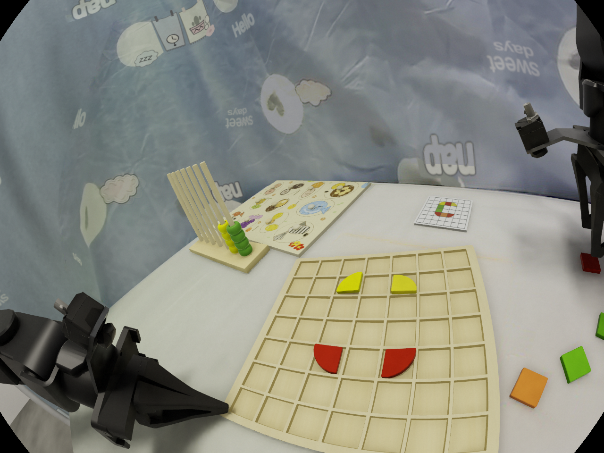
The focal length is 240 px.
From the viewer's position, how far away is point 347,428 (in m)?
0.131

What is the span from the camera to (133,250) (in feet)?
1.511

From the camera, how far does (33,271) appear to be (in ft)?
0.944

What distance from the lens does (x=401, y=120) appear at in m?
0.331

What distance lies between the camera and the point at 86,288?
1.243 feet

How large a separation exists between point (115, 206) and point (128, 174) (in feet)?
0.256

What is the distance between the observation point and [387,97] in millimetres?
319

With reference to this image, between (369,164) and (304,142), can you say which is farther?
(304,142)

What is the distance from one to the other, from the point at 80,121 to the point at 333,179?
0.609 metres

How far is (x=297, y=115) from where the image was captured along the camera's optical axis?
0.493 metres

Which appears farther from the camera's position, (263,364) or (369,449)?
(263,364)

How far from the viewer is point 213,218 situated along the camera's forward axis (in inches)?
15.04

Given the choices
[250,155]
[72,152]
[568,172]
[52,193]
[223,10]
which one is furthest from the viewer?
[250,155]

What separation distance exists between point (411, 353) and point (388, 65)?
0.350 meters

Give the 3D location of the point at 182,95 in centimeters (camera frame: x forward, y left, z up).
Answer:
(49.4, 29.6, 32.5)

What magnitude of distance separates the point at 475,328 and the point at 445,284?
0.057 meters

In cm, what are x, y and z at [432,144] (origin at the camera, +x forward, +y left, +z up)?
(32.6, -20.2, 12.7)
